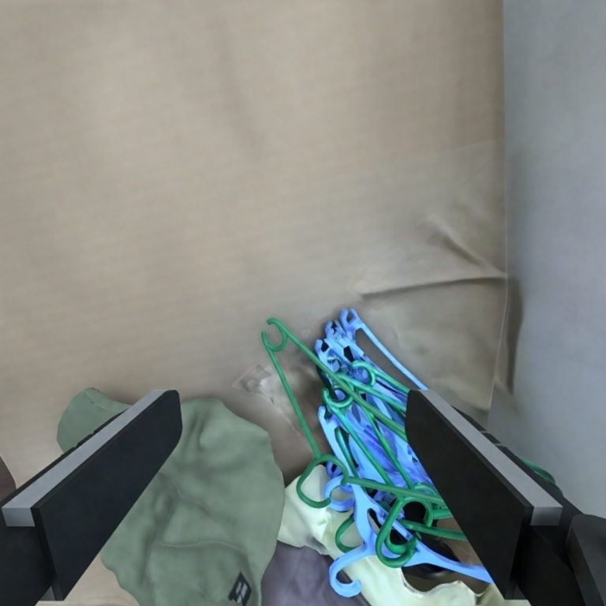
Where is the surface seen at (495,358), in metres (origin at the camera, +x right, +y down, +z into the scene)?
(0.300, 0.087, 0.296)

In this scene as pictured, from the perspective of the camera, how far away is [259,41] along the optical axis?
22.3 centimetres

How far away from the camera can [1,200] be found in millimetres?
259

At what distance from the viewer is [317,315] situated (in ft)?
0.92

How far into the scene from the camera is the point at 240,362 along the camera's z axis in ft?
0.98

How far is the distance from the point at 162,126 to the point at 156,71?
57mm

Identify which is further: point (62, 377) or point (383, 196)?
point (62, 377)

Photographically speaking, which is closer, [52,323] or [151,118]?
[151,118]

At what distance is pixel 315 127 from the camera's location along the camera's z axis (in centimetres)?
23.9

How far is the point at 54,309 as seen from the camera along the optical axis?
11.46 inches

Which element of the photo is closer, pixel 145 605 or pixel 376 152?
pixel 376 152

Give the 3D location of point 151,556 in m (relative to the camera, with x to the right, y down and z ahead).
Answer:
(-0.218, 0.366, 0.274)

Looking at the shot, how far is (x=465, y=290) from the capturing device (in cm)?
27.8

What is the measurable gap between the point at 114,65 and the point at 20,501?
41.5 centimetres

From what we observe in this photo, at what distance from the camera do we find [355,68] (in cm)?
22.8

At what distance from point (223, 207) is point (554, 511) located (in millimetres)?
318

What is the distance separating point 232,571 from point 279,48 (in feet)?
2.35
